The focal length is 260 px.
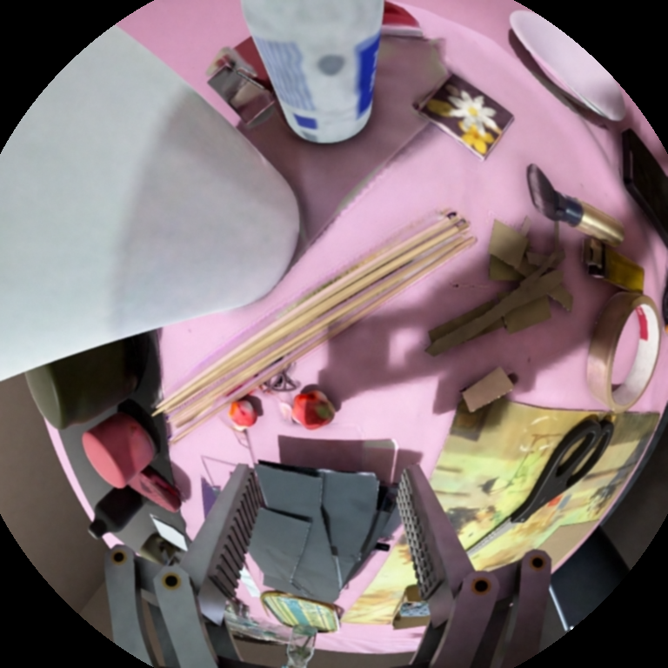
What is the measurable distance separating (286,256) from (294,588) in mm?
364

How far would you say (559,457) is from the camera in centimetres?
13.3

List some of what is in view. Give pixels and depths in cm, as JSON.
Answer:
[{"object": "dark card", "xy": [315, 562], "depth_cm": 17.2}, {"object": "tape roll", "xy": [622, 398], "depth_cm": 11.5}, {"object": "red rosebud", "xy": [321, 410], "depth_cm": 14.3}, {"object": "dark bottle", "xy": [106, 520], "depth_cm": 14.4}]

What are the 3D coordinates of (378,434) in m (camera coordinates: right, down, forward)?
(0.029, 0.064, 0.157)

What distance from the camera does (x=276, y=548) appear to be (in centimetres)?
17.1

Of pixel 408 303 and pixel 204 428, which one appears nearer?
pixel 408 303

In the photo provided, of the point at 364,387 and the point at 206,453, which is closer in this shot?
the point at 364,387

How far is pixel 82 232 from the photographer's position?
0.024 m

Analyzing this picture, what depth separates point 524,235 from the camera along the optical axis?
0.383ft

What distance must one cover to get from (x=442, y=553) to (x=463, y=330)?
110mm

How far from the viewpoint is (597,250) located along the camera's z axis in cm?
10.2

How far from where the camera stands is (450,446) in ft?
0.496

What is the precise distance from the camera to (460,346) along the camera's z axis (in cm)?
13.9

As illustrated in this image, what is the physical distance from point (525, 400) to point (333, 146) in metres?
0.202

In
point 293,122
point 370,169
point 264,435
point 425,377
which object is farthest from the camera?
point 264,435

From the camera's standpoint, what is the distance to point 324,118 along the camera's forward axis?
0.094 meters

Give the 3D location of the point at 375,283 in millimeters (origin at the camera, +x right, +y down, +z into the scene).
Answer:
(22, -27, 138)

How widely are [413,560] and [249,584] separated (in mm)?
354
